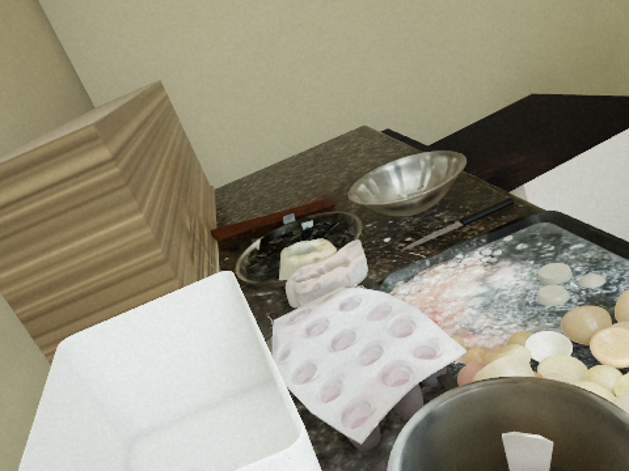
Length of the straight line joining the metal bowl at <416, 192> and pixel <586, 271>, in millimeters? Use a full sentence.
A string stretched from the metal bowl at <416, 192> to pixel <586, 271> would measure 473mm.
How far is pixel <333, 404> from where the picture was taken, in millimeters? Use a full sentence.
Looking through the camera, pixel <333, 404> is about 601mm away.
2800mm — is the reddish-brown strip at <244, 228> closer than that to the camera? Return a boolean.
true
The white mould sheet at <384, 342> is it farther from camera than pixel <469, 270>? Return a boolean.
false
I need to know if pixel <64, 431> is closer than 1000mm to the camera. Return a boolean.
true
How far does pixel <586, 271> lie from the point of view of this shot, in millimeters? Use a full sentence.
Measured from the camera, pixel <586, 271> is 714mm away.
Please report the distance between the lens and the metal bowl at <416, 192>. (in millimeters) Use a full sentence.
The depth of the metal bowl at <416, 192> is 1144mm.
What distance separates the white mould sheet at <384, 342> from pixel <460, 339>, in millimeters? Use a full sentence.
A string stretched from the white mould sheet at <384, 342> to pixel <460, 339> would measure 97mm.
